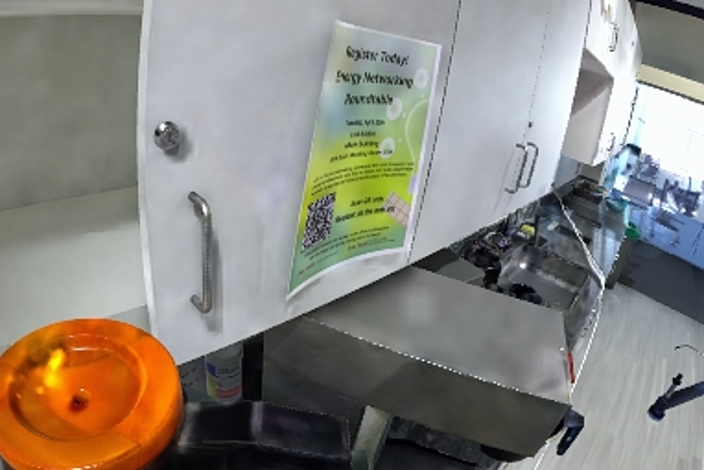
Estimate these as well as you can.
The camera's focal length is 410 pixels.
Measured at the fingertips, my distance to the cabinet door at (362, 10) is 38.1 centimetres.
